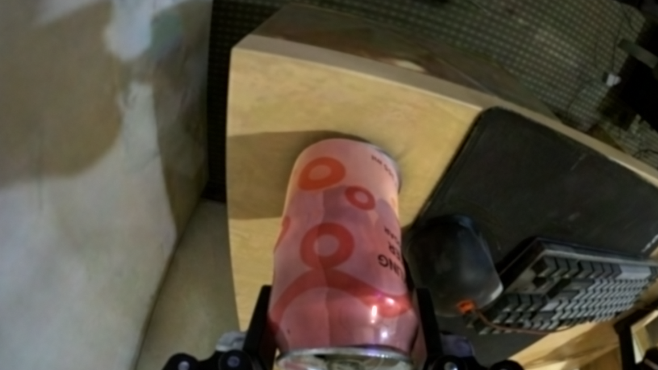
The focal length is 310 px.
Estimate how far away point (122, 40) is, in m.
0.407
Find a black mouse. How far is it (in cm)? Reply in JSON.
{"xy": [432, 261], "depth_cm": 20.9}
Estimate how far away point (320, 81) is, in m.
0.156
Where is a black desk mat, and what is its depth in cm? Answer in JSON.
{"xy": [506, 177], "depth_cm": 19.7}
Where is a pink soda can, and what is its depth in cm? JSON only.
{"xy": [373, 331], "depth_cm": 9.3}
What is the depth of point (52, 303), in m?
0.287
